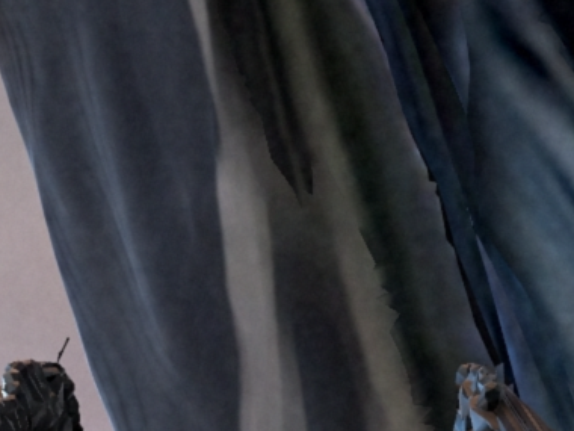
Question: Kindly provide the distance between pixel (302, 286) and pixel (348, 153). (Unit: cm)
Answer: 3.2

Question: please estimate depth for pixel (348, 153)
(Unit: cm)
Answer: 20.2

Question: Give me the depth of pixel (283, 274). (Unit: cm)
Answer: 21.7

Question: How far is pixel (485, 415) from where the picture was taken in cm?
Answer: 8.7

Question: Could you estimate how far pixel (302, 286) is from the camera in cm?
Answer: 21.3

Question: Can you measure pixel (262, 138) to pixel (438, 339) in cm?
Answer: 5.7

Question: Length of the straight line joining pixel (485, 415) and pixel (283, 274) in cm?
Answer: 13.1

